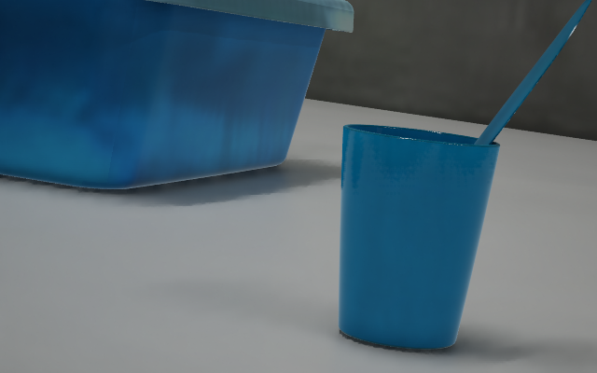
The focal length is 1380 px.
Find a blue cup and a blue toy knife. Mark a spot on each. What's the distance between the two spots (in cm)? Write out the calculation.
Blue cup: at (409, 215), depth ≈ 34.1 cm
Blue toy knife: at (533, 77), depth ≈ 35.4 cm
Gap across the image ≈ 4.8 cm
Depth gap = 35.4 - 34.1 = 1.3 cm
Straight-line distance = √(gap across the image² + depth gap²) = √(4.8² + 1.3²) = 5.0 cm
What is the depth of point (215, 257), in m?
0.45
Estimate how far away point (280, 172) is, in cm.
74.8
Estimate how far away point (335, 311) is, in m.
0.39
